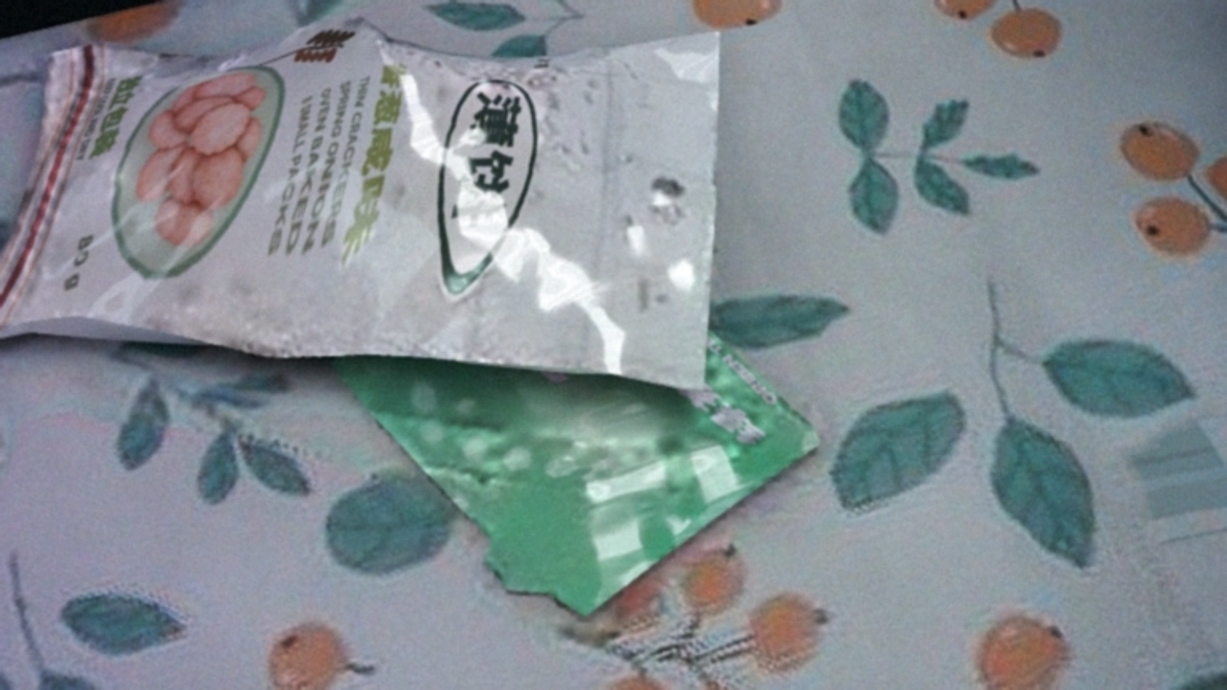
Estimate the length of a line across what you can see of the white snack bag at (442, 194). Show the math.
Actual size ≈ 20.5 cm
Opposite edges: (32, 169), (715, 212)
Size in the image = √((715 - 32)² + (212 - 169)²) = 684 px
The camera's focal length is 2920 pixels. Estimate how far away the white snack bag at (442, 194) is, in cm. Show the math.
Distance = focal length × actual size / size in the image = 2920 × 20.5 / 684 = 87.5 cm
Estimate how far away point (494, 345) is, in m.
0.810
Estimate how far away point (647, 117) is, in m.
0.841
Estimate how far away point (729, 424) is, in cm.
82.3
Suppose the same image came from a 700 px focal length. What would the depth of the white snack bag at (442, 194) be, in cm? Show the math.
Distance = focal length × actual size / size in the image = 700 × 20.5 / 684 = 21.0 cm
